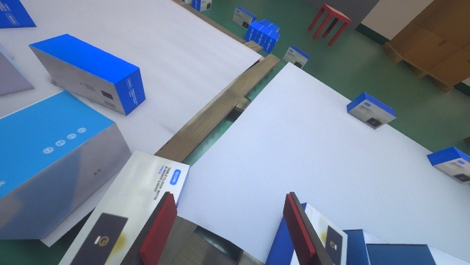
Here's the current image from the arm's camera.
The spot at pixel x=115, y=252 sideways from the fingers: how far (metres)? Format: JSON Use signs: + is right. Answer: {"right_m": -0.141}
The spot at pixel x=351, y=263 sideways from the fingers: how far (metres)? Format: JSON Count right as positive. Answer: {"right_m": 0.225}
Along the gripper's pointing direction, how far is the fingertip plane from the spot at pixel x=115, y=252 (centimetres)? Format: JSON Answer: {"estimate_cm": 1.5}
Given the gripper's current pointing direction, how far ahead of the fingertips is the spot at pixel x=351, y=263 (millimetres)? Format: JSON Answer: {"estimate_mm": 63}
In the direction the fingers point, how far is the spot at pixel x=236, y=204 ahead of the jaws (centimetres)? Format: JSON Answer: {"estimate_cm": 14.3}
